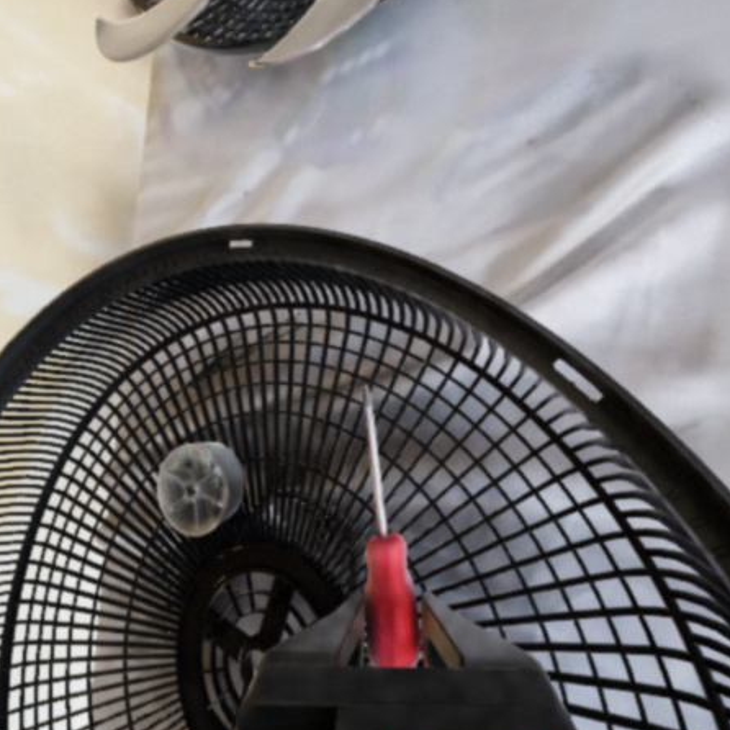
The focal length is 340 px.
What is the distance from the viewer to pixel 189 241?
16.1 centimetres

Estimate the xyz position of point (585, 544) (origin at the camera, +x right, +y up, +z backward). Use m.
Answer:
(0.087, -0.070, -0.128)

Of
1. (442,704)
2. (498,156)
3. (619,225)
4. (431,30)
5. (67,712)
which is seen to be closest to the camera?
(442,704)

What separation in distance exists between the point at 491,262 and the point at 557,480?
0.116 m

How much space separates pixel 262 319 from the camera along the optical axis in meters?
0.248

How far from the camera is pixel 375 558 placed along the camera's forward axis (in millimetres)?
141

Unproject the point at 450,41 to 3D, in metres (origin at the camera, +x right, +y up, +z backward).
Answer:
(0.055, 0.205, -0.205)

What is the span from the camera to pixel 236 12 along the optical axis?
9.85 inches

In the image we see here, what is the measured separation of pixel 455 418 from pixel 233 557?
0.158m

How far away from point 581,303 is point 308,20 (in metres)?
0.194

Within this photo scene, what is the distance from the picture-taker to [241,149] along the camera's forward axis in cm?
27.2

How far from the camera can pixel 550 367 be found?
0.314ft

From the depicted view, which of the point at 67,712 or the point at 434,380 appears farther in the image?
the point at 67,712

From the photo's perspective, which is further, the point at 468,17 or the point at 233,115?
the point at 233,115

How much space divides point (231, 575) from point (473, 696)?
178 mm

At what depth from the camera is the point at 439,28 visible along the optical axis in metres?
0.209

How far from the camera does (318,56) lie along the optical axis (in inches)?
9.76
